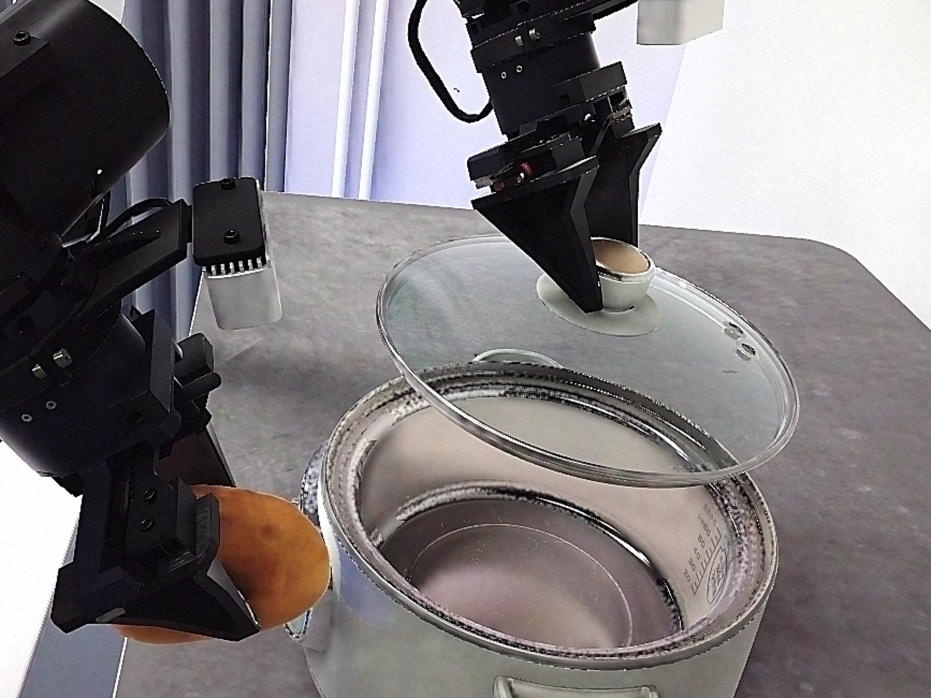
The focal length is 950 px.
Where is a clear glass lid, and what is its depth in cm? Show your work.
Position in the image: (626, 371)
Edge pixels: (380, 286), (795, 425)
Span in pixels = √((795 − 380)² + (425 − 286)²) = 438 px
Physical span ≈ 23.0 cm
Distance = focal length × physical span / span in pixels = 950 × 23.0 / 438 = 49.9 cm
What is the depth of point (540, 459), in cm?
43.3
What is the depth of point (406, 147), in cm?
178.3
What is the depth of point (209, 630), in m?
0.357
